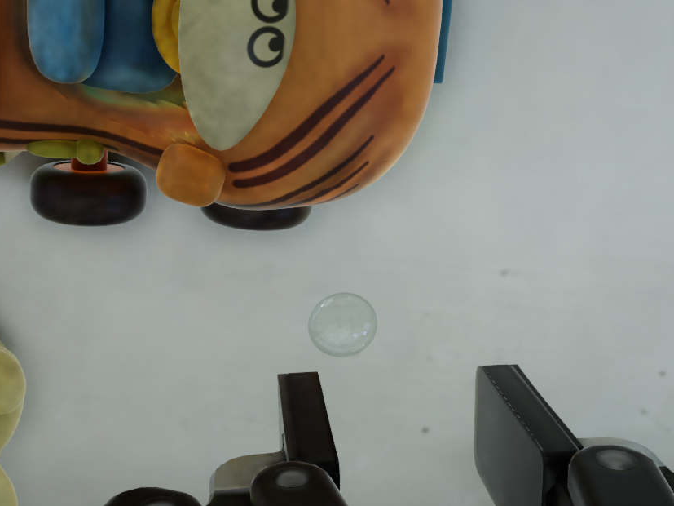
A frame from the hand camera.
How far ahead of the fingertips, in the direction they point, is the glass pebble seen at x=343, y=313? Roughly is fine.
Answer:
Estimated 8 cm.
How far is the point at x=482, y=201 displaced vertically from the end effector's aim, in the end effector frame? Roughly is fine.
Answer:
Target offset 2 cm up.
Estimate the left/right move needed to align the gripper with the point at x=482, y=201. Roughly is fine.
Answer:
Probably 4 cm right.
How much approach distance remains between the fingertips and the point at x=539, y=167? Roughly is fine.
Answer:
Close to 9 cm.
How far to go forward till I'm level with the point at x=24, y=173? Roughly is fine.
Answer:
Estimated 9 cm.
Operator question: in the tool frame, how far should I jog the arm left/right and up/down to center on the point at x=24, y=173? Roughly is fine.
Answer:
Shift 9 cm left and 3 cm up.
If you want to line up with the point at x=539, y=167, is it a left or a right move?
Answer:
Hmm, right.
